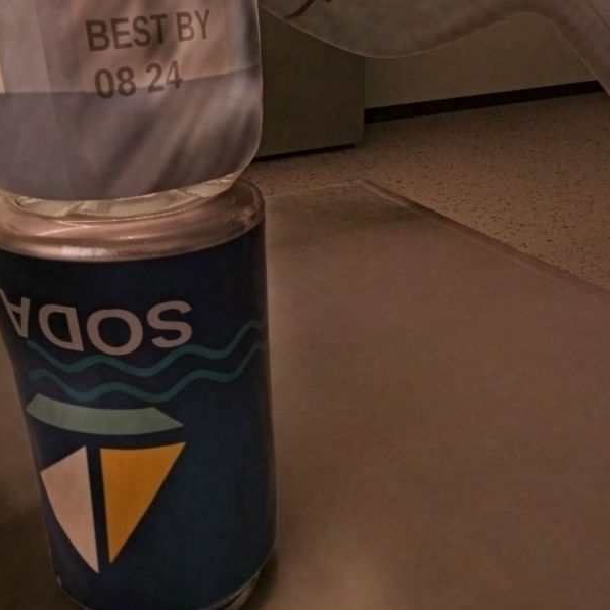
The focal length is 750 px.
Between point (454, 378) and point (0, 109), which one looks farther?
point (454, 378)

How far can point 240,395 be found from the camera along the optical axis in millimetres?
179

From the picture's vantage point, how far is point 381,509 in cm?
25.1

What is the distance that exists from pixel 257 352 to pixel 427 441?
0.125 m

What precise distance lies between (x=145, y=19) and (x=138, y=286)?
5.1 cm

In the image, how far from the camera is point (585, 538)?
238mm

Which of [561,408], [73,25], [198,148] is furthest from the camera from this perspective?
[561,408]

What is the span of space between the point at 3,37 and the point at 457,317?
0.285 m

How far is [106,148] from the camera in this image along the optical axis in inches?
5.50

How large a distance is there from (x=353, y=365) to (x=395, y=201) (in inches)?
9.43

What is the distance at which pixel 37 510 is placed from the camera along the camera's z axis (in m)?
0.252

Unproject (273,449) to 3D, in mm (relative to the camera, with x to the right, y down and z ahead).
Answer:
(-9, 39, 205)

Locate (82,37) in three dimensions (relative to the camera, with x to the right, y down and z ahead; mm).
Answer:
(-39, -46, 130)

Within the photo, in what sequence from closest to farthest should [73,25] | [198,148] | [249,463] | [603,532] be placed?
[73,25] < [198,148] < [249,463] < [603,532]

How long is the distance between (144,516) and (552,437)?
0.560 feet

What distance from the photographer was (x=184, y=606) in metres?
0.193

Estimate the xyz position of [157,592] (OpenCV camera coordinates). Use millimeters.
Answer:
(-37, 72, 188)

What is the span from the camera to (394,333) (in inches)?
14.33

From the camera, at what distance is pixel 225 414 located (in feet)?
0.580

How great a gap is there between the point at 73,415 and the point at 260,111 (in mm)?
80

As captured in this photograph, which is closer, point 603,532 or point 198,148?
point 198,148

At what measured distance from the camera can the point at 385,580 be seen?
0.731ft
